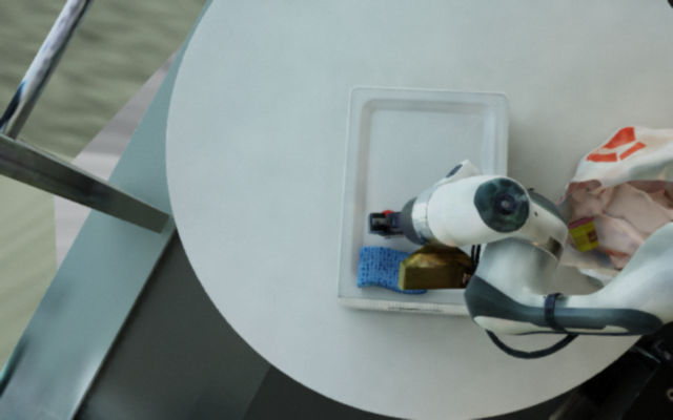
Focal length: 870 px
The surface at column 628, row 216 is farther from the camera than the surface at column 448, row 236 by 0.32 m.
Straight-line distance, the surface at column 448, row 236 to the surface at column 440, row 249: 0.08 m.
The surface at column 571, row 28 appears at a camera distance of 1.61 m.
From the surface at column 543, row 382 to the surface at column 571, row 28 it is 0.65 m.
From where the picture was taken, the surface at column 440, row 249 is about 1.23 m away.
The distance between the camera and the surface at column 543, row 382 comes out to 1.54 m.
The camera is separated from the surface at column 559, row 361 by 1.54 m.
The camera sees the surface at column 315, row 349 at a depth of 1.57 m.
